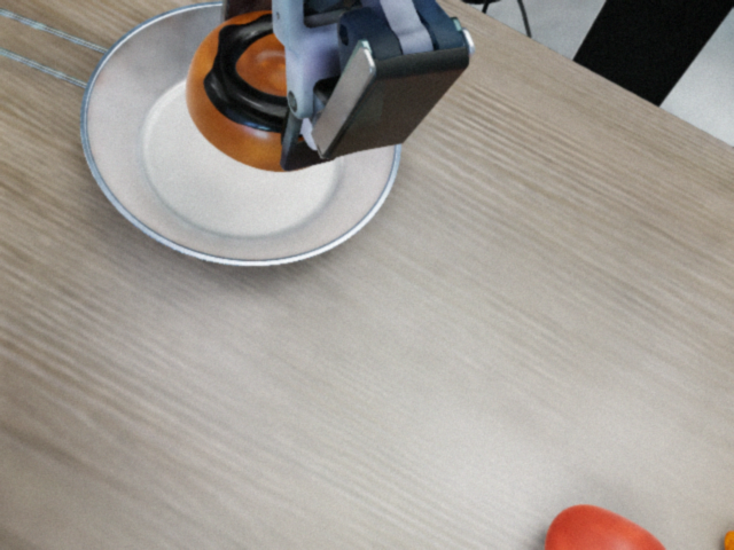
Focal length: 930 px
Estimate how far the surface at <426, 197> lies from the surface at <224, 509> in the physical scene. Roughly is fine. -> ~0.17 m.
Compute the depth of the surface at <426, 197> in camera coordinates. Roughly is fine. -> ~0.43 m.
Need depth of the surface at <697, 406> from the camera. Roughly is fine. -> ~0.40 m.
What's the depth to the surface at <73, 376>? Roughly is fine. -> ~0.36 m.
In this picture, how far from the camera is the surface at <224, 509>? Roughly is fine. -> ~0.35 m.
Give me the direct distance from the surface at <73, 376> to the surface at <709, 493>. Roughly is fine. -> ~0.26 m.
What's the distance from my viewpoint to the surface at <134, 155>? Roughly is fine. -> ~0.40 m.
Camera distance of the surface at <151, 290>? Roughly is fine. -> ~0.38 m.
